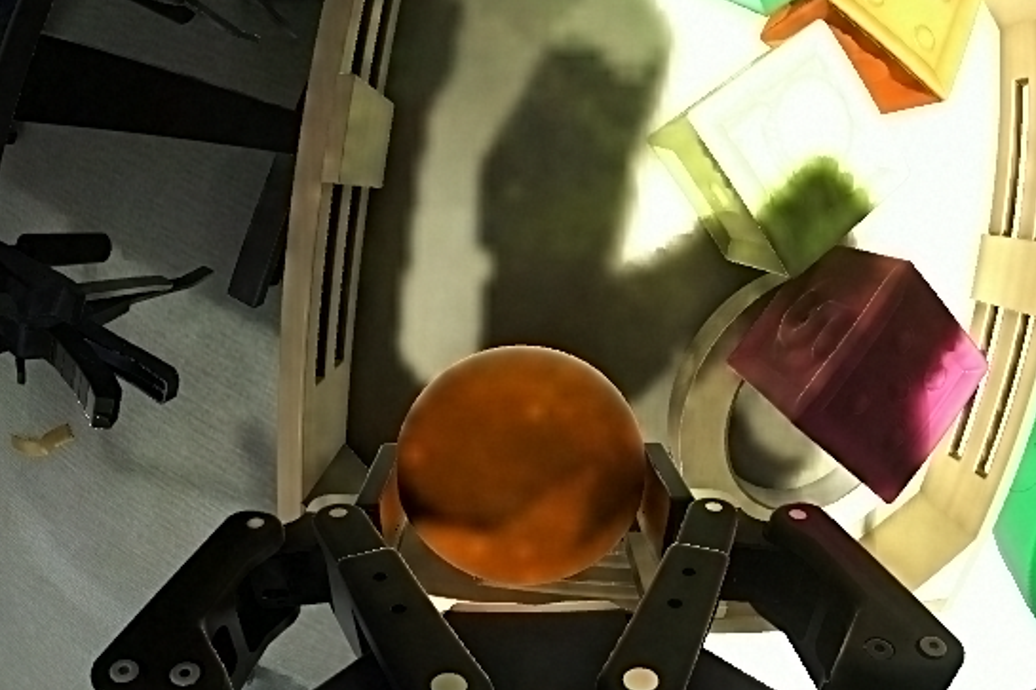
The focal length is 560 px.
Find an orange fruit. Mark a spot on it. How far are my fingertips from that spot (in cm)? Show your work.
Where the fingertips would meet: at (520, 462), depth ≈ 16.2 cm
Orange fruit: at (538, 443), depth ≈ 12.2 cm
Ahead = object depth − fingertip depth = 12.2 − 16.2 = -4.0 cm
Right of the fingertips ≈ 0.3 cm
Down from the fingertips ≈ -1.6 cm
Total distance = √(ahead² + right² + down²) = √((-4.0)² + 0.3² + (-1.6)²) = 4.3 cm
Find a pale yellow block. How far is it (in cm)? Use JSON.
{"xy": [744, 139], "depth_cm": 13.3}
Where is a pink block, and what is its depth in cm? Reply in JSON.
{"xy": [850, 371], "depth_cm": 12.4}
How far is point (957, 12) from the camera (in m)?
0.121
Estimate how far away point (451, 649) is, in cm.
6.8
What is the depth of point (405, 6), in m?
0.176
